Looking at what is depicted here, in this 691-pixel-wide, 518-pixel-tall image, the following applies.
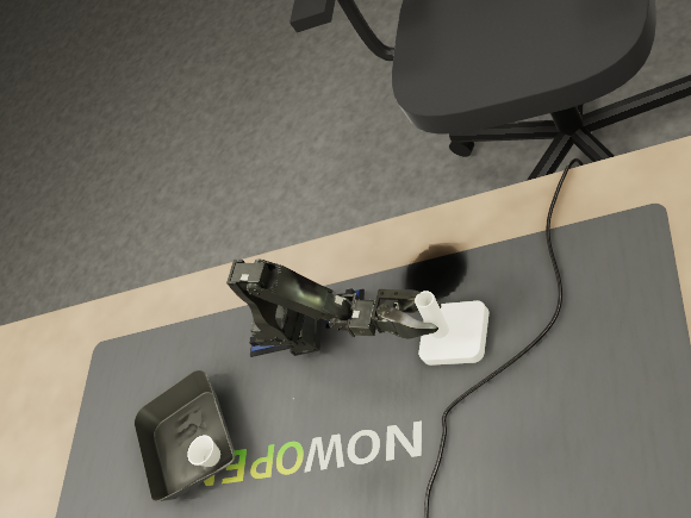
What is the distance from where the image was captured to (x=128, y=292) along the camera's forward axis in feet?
4.414

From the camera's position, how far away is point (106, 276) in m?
2.629

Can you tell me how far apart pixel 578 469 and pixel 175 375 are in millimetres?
557

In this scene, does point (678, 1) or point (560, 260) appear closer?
point (560, 260)

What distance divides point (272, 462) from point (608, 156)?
1092 millimetres

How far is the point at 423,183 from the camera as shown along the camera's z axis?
2217mm

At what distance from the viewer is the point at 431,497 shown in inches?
36.80

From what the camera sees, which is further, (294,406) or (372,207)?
(372,207)

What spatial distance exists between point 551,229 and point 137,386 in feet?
1.912

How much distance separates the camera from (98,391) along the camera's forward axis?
1.262 metres

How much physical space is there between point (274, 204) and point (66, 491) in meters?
1.338

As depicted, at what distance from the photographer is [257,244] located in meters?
2.390

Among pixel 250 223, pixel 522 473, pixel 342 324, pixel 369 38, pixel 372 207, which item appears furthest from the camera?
pixel 250 223

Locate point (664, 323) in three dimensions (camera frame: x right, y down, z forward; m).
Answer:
(0.318, 0.064, 0.910)

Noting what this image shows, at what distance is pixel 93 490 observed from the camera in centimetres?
117.0

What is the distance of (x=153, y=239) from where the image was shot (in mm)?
2613

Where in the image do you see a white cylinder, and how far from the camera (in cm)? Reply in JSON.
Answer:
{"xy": [427, 298], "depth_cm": 94.8}

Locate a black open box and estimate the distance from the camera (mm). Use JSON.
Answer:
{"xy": [166, 450], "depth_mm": 1141}

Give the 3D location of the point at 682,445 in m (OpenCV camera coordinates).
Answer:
(0.310, 0.172, 0.839)
